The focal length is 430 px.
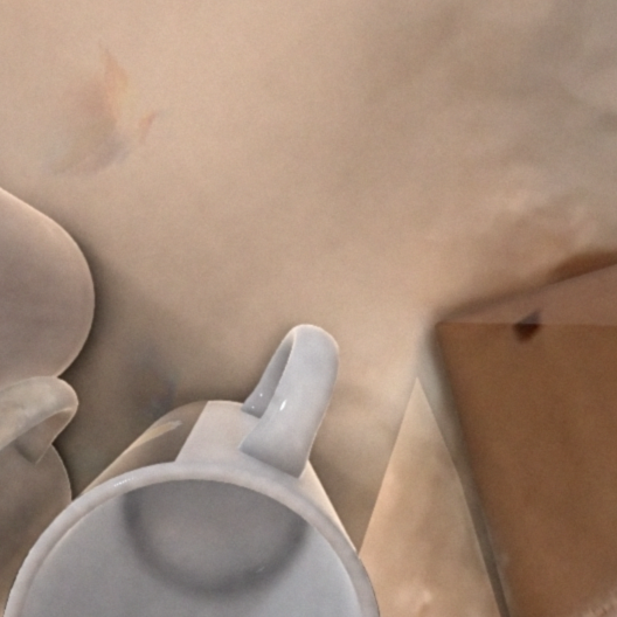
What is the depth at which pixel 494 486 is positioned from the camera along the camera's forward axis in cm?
17.5

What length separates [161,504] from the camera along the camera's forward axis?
16.3 centimetres

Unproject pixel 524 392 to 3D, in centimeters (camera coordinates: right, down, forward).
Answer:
(6.5, 2.9, 14.5)

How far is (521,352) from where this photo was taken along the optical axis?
141 millimetres

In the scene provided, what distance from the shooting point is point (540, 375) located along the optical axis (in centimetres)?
13.6

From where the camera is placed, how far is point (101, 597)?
0.389ft

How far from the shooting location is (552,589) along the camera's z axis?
0.508 ft

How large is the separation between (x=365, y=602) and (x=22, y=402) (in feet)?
0.317

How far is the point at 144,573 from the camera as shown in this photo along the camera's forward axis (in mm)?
150

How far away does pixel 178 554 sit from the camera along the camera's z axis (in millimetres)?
162

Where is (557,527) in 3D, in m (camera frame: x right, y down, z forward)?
(0.077, 0.072, 0.145)

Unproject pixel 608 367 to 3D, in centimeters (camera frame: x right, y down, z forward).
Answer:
(6.9, 1.6, 11.3)

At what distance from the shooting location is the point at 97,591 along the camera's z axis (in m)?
0.118

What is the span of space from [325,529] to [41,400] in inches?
3.29
